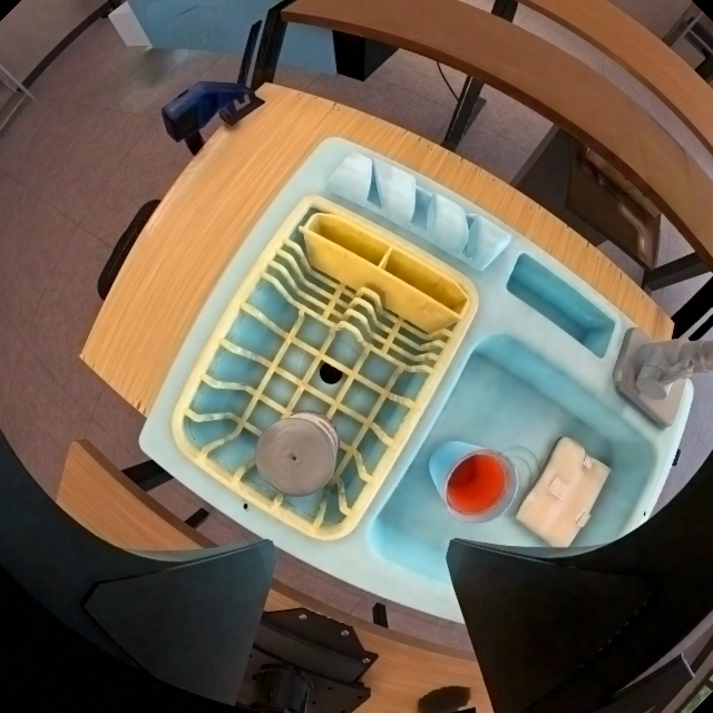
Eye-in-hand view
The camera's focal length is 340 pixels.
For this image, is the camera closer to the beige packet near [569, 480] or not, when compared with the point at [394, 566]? No
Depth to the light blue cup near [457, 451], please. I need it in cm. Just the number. 20.2
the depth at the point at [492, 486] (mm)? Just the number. 204
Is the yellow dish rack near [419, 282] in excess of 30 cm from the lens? No
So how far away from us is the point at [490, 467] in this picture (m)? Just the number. 0.210
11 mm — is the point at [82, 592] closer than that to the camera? No
